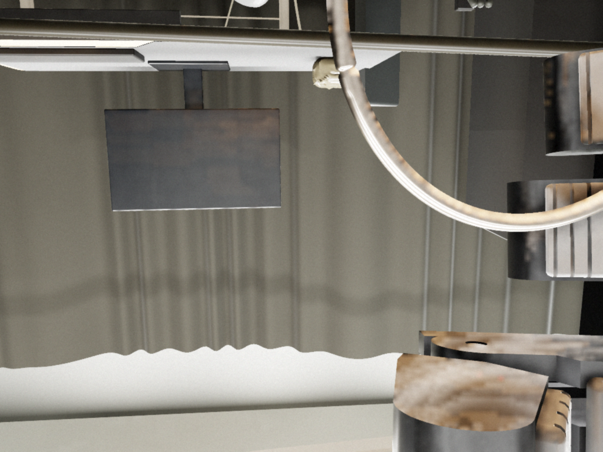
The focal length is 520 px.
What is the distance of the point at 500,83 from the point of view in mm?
1724

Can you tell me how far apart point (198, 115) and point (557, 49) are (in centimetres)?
105.5

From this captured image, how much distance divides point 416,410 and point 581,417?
34mm

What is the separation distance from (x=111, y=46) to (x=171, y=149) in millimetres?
437

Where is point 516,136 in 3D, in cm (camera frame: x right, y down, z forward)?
(66.9, -27.7, 160.1)

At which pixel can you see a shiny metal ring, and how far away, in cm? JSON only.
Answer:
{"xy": [343, 35], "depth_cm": 9.2}

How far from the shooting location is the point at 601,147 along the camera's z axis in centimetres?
11.7

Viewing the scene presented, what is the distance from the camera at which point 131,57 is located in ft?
4.446

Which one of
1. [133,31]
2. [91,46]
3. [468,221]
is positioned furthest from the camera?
[91,46]

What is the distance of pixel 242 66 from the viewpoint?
170.3 cm

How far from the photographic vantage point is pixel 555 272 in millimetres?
114

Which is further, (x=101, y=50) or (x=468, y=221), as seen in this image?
(x=101, y=50)

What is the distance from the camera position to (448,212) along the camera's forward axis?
0.104 meters

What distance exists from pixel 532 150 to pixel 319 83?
2.207 ft

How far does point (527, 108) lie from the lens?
5.019 feet

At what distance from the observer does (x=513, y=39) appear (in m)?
1.064

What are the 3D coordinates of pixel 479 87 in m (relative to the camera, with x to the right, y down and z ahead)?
(0.662, -0.513, 1.915)
